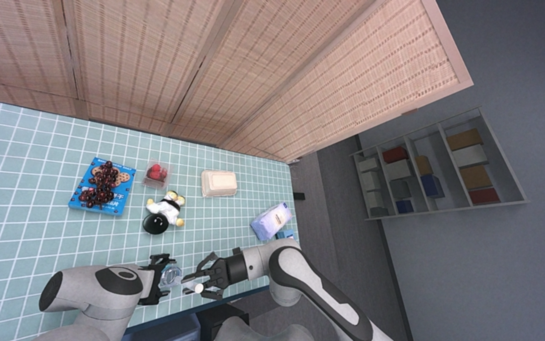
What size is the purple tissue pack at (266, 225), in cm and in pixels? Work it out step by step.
True size ≈ 22.8 cm
Edge pixels: (254, 233), (289, 211)
Size in pixels = sqrt((289 - 254)^2 + (233 - 211)^2) = 41 px
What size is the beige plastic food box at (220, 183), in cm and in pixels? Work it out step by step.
True size ≈ 15.9 cm
Edge pixels: (202, 183), (236, 183)
Size in pixels = 236 - 202 = 34 px
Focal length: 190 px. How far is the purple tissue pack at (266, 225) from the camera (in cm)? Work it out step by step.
Depth = focal length * true size / size in pixels = 190 * 22.8 / 41 = 105.7 cm
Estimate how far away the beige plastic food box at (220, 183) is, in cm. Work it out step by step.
Depth = focal length * true size / size in pixels = 190 * 15.9 / 34 = 88.9 cm
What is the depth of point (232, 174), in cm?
95.7
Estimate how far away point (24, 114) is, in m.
0.60
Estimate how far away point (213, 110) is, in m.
1.34
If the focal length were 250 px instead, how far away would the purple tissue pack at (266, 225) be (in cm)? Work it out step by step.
Depth = focal length * true size / size in pixels = 250 * 22.8 / 41 = 139.0 cm
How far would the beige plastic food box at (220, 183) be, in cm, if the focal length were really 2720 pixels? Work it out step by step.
Depth = focal length * true size / size in pixels = 2720 * 15.9 / 34 = 1272.0 cm
